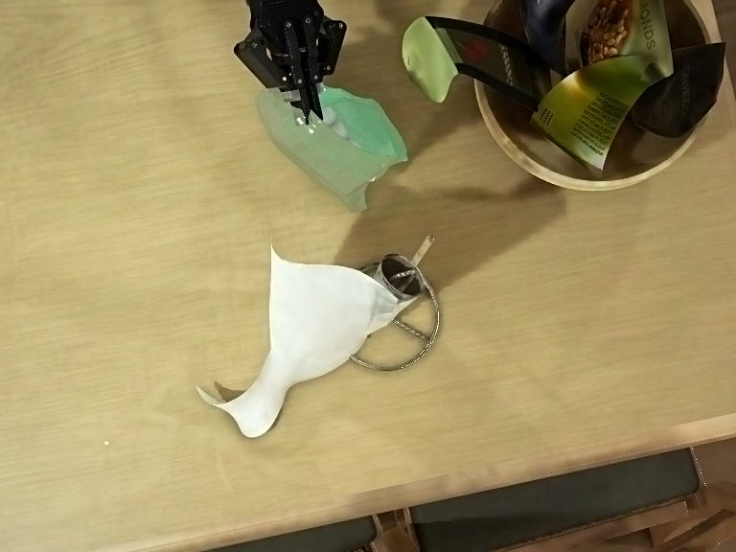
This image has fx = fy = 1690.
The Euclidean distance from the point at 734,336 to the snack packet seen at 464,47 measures 0.5 meters.
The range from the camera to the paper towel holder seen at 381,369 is 1.9 meters.
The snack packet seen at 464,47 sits 1.8 meters from the camera.
